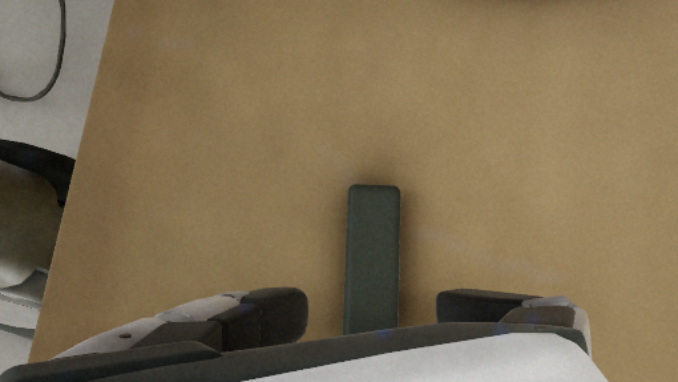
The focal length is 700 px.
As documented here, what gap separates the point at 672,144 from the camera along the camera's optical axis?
27.3cm

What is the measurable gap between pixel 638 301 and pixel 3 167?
1.030 feet

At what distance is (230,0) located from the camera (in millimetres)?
291

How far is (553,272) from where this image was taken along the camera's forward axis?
0.862ft

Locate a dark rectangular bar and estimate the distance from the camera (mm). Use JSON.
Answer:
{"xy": [372, 238], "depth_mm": 257}

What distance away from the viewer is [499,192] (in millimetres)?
270

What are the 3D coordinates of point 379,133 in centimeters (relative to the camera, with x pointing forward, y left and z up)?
(27.6, -1.6, 2.3)

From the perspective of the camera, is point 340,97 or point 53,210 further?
point 53,210

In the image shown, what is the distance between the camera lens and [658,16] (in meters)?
0.285

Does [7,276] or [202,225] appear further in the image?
[7,276]

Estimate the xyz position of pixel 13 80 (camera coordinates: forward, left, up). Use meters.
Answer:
(0.786, 0.354, 0.121)

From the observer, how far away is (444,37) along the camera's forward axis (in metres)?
0.285

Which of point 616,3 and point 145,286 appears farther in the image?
point 616,3

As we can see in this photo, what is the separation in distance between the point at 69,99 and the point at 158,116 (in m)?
0.551

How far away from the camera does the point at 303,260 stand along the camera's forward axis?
0.266m

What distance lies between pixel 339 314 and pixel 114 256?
0.087 m

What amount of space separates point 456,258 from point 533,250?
0.098 feet

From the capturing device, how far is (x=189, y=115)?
28.0cm
